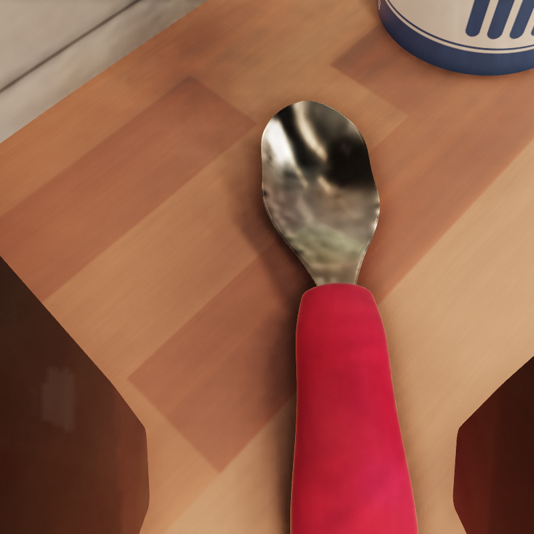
1. Along the approach axis only, how far from the fingertips to the red handled utensil at [335, 378]? (in metres) Use a full sentence.
The gripper's remaining advance to be level with the red handled utensil at [335, 378] is 0.035 metres.
2. What left/right and up/down correction puts pixel [276, 79] dead ahead of the jaws? (in metres) Use a full sentence.
For a straight-on approach to pixel [276, 79], shift the end effector 0.004 metres to the left and 0.061 metres up.
3. Which way is the red handled utensil at [335, 378] from the fingertips, left or right, and how far? (in metres) Use a full sentence.
To be in line with the red handled utensil at [335, 378], the fingertips should slide 0.008 metres to the right.
4. How far away does pixel [276, 79] sit from the point where this was shot? (in metres) Tell me briefly.
Pixel [276, 79] appears at a camera distance of 0.176 metres.
